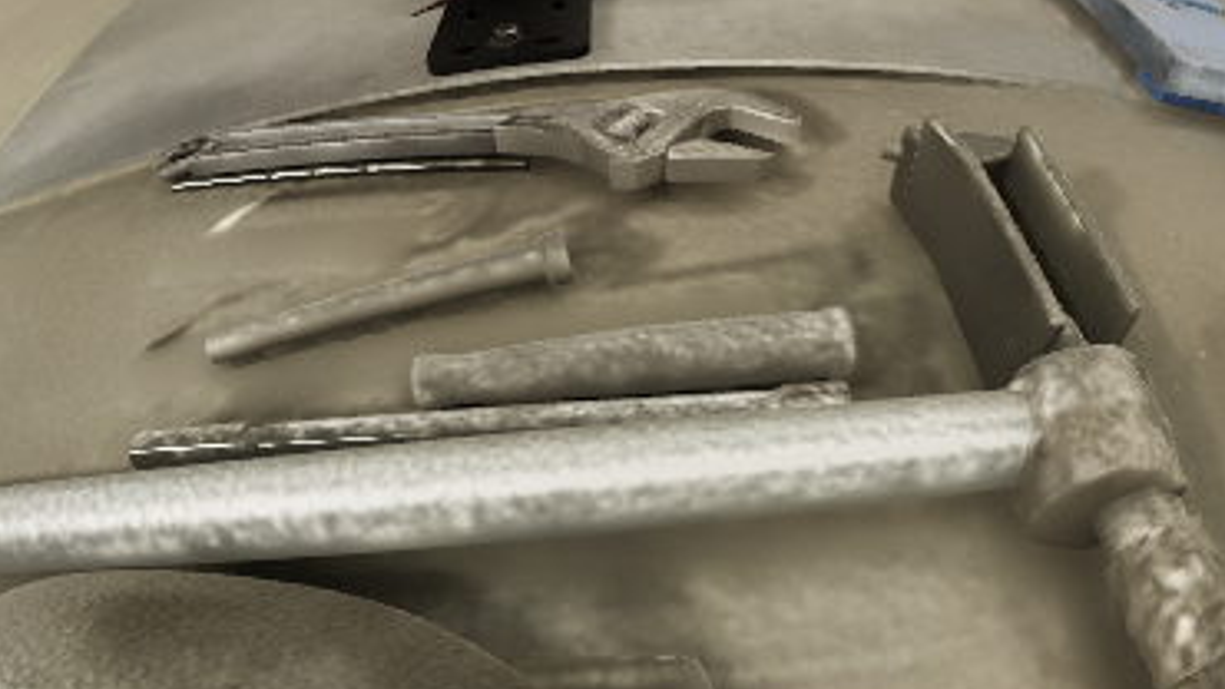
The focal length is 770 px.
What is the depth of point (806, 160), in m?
0.258
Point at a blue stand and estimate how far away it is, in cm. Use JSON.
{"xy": [1183, 38], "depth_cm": 30.2}
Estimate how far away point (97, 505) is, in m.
0.140
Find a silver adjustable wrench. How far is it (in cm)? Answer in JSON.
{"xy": [637, 130], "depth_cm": 24.6}
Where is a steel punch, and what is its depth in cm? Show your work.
Location: (786, 359)
Edges: (410, 375), (854, 343)
Apparent size = √((854 − 410)² + (375 − 343)²) = 445 px
Real size ≈ 11.0 cm
Depth = focal length × real size ÷ apparent size = 770 × 11.0 ÷ 445 = 19.0 cm
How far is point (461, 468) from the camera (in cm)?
14.9
